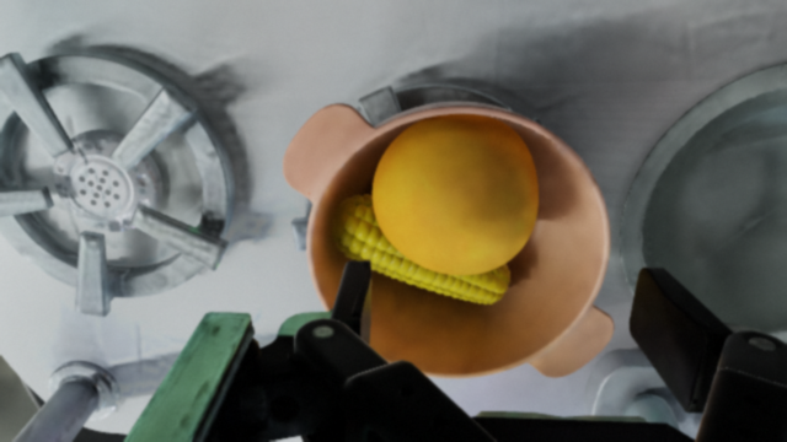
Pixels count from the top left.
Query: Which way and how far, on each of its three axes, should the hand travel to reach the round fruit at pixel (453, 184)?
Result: left: 0.012 metres, up: 0.019 metres and forward: 0.034 metres
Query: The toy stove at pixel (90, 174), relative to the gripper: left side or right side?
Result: left
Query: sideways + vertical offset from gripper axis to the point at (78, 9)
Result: left: 0.184 metres and up: 0.077 metres
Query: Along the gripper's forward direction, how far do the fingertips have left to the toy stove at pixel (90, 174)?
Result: 0.117 metres
